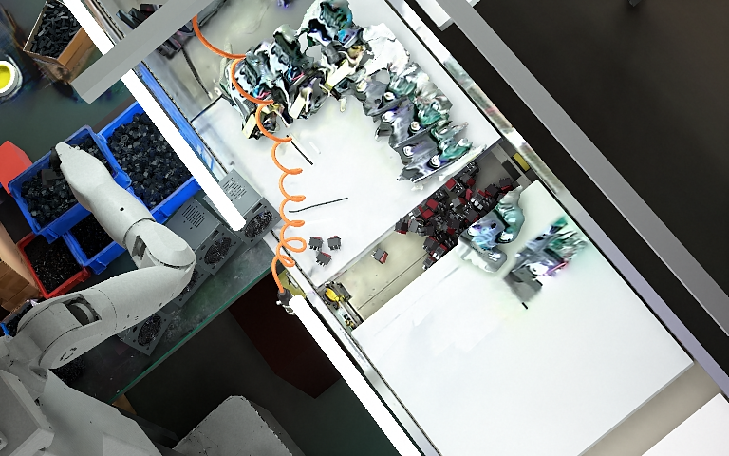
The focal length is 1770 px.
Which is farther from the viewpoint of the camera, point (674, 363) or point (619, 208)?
point (674, 363)

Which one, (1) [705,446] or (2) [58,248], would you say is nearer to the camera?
(1) [705,446]

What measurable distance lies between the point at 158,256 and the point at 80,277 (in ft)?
2.30

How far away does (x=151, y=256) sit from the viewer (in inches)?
157.54

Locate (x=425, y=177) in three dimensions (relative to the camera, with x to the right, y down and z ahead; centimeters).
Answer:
(15.3, -12.7, 442.4)

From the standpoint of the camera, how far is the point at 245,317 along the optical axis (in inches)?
194.55

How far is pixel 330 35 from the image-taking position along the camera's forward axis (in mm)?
4505

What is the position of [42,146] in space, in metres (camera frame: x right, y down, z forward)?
(-0.872, -0.220, 4.803)

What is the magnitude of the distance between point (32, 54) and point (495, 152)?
131.6 centimetres

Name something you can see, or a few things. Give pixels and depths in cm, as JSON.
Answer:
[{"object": "grey panel", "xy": [203, 239], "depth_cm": 457.1}, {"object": "orange coiled air hose", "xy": [287, 221], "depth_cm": 417.6}]

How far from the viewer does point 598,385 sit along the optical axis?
4177 millimetres

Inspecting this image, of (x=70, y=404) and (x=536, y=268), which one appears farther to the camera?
(x=536, y=268)

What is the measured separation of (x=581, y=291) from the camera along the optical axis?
4.25 metres

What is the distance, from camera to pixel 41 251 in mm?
4667

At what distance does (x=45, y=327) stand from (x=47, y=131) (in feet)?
4.17

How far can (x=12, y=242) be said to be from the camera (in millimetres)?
4732

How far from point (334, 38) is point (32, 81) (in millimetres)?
918

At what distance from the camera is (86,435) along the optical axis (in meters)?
3.86
